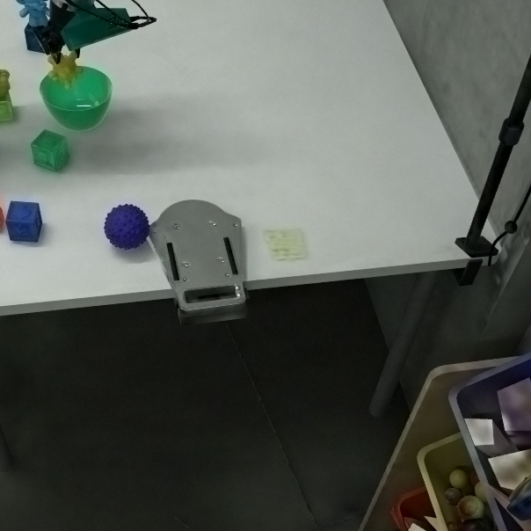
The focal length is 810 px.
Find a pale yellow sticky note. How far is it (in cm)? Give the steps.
Position in the image: (277, 240)
Edges: (268, 245), (303, 243)
Size in the image = √((303 − 268)² + (245 − 243)²) = 35 px
Physical size ≈ 7.0 cm
Distance = focal length × physical size / size in the image = 810 × 7.0 / 35 = 162.0 cm
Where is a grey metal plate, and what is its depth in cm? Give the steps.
Position in the image: (212, 283)
Edges: (160, 266), (241, 255)
Size in the image = √((241 − 160)² + (266 − 255)²) = 82 px
Physical size ≈ 15.7 cm
Distance = focal length × physical size / size in the image = 810 × 15.7 / 82 = 155.1 cm
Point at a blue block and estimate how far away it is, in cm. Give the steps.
Position in the image: (18, 228)
Edges: (22, 241), (25, 202)
Size in the image = √((25 − 22)² + (241 − 202)²) = 39 px
Physical size ≈ 7.5 cm
Distance = focal length × physical size / size in the image = 810 × 7.5 / 39 = 155.8 cm
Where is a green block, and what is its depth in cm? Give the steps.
Position in the image: (47, 143)
Edges: (31, 143), (69, 158)
Size in the image = √((69 − 31)² + (158 − 143)²) = 41 px
Physical size ≈ 8.5 cm
Distance = focal length × physical size / size in the image = 810 × 8.5 / 41 = 167.9 cm
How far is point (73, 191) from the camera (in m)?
1.65
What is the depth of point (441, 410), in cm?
138.3
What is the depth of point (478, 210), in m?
1.55
